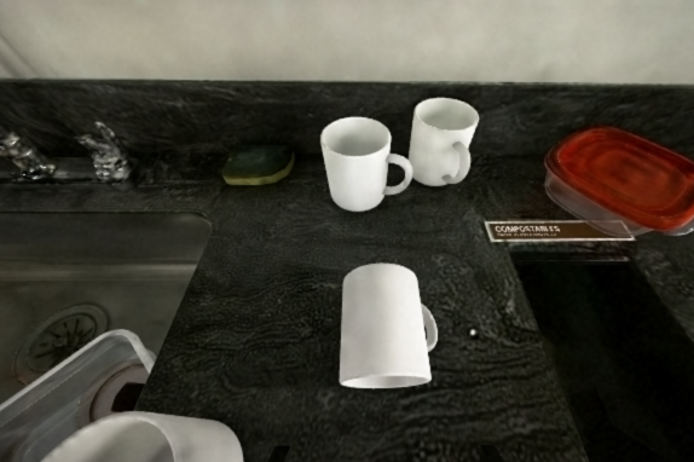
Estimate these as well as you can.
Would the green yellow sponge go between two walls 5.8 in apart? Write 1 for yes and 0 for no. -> 1
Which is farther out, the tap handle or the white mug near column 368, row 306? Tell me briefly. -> the tap handle
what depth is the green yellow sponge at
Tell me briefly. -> 14.5 in from the camera.
